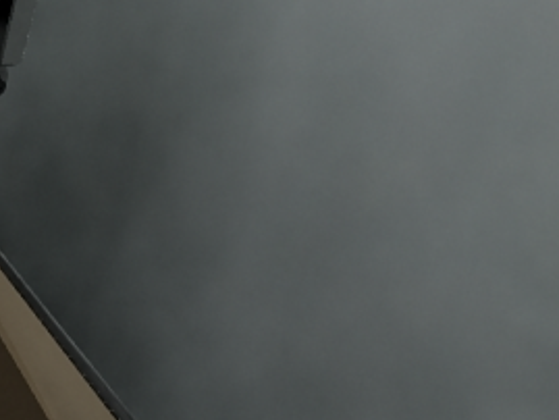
1. What distance separates pixel (478, 188) from the camera in m? Return JSON.
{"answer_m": 0.242}
2. Now find how far pixel (302, 250) is from pixel (478, 217). Use m. Return JSON.
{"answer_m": 0.066}
3. Quick one: depth of pixel (528, 271) in m? Return JSON.
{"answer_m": 0.251}
